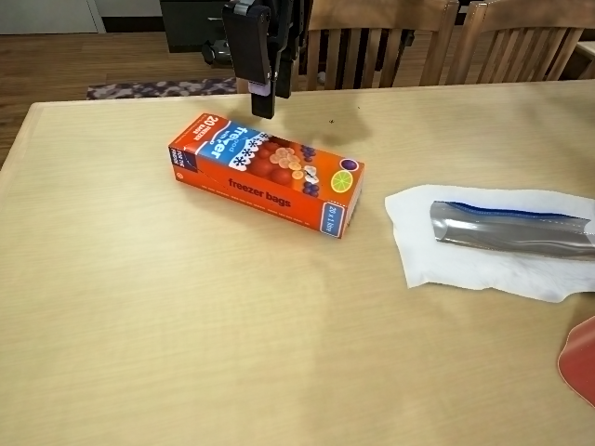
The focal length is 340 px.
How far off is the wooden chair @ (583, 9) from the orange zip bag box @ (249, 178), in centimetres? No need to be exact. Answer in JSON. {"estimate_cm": 93}
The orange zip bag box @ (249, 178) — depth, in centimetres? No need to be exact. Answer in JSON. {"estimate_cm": 37}
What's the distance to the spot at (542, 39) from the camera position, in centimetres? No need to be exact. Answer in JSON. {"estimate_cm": 81}
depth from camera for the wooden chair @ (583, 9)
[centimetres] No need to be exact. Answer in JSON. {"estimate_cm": 78}
